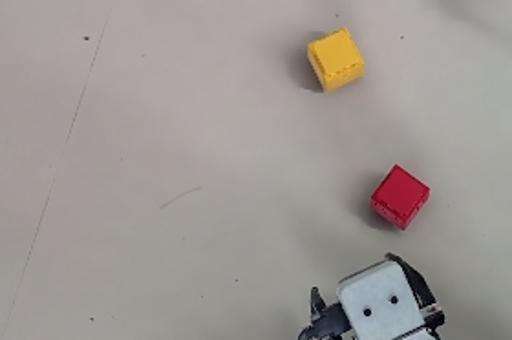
Would the red block at (399, 205) go between two walls 0.02 meters apart? Return a boolean.
False
